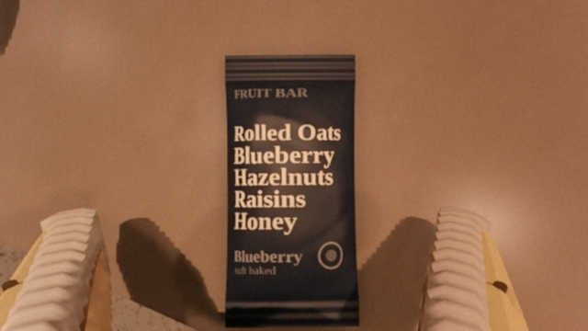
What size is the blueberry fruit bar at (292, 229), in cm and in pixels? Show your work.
Actual size ≈ 12.6 cm
Edges: (292, 55), (292, 327)
Size in pixels = 327 - 55 = 272 px
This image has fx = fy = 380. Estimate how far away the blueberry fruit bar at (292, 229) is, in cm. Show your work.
Depth = focal length * actual size / size in pixels = 380 * 12.6 / 272 = 17.6 cm
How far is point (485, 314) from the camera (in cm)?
7.5
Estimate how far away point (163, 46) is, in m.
0.185
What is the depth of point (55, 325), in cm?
7.0
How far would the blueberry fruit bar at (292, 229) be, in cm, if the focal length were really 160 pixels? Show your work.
Depth = focal length * actual size / size in pixels = 160 * 12.6 / 272 = 7.4 cm
